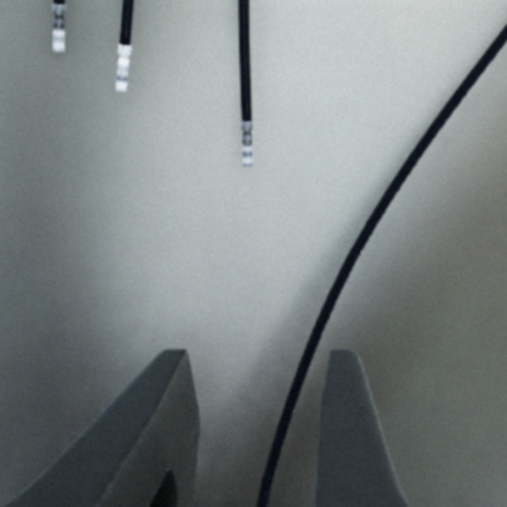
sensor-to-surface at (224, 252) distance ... 17.8 centimetres
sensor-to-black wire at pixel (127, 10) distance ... 16.7 centimetres
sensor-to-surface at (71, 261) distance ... 17.7 centimetres
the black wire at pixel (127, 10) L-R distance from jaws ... left by 2.7 centimetres
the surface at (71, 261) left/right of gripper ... left
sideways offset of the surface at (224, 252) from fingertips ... left by 1.3 centimetres
